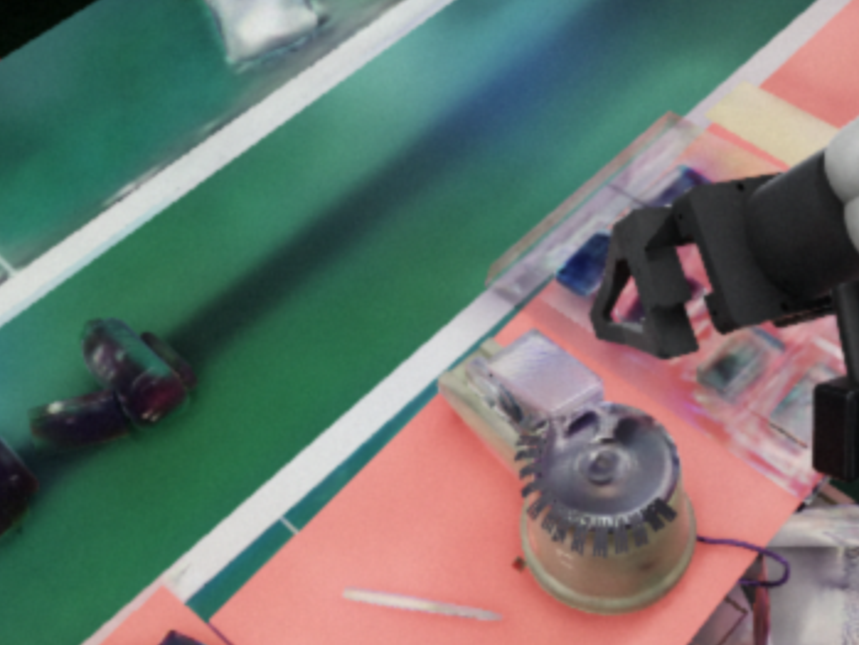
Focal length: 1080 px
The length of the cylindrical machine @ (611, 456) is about 23.3 centimetres.
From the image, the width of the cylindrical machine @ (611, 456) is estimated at 11.8 centimetres.
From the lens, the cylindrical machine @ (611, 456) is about 80.0 centimetres away.
